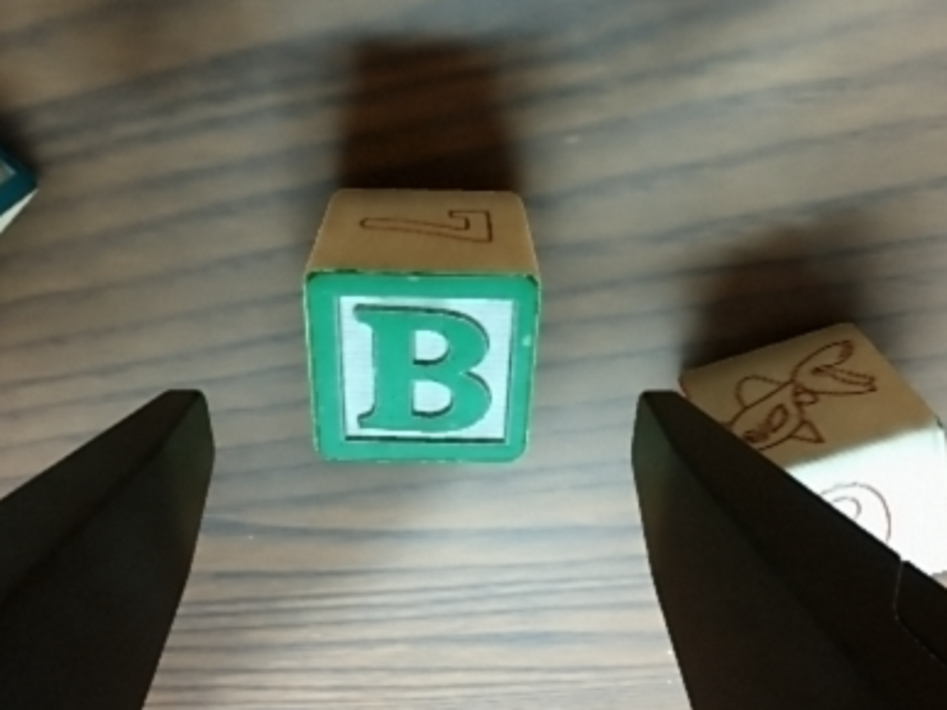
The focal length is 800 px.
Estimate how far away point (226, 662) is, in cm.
17.8
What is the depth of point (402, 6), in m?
0.112
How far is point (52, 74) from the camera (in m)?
0.117
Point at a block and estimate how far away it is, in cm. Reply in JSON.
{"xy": [402, 346], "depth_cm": 10.3}
